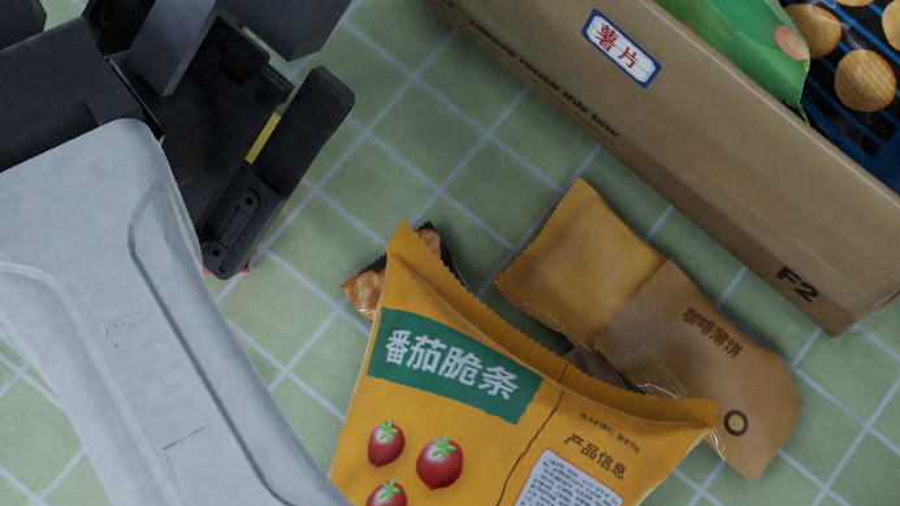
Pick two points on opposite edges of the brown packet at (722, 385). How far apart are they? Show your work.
Real size ~ 10.0 cm
Opposite edges: (629, 301), (784, 442)
Size in the image = sqrt((784 - 629)**2 + (442 - 301)**2) = 210 px
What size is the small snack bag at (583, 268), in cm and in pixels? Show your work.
Real size ~ 6.5 cm
Opposite edges: (540, 322), (622, 220)
Size in the image = sqrt((622 - 540)**2 + (322 - 220)**2) = 131 px
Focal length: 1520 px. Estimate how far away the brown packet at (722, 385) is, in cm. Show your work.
Depth = focal length * real size / size in the image = 1520 * 10.0 / 210 = 72.4 cm
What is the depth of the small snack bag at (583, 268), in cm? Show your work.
Depth = focal length * real size / size in the image = 1520 * 6.5 / 131 = 75.4 cm
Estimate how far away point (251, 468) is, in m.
0.36
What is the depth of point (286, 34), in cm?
54.2
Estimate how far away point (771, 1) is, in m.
0.69
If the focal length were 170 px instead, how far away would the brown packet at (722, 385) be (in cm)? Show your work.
Depth = focal length * real size / size in the image = 170 * 10.0 / 210 = 8.1 cm
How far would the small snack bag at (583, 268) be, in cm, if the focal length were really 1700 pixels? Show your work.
Depth = focal length * real size / size in the image = 1700 * 6.5 / 131 = 84.4 cm
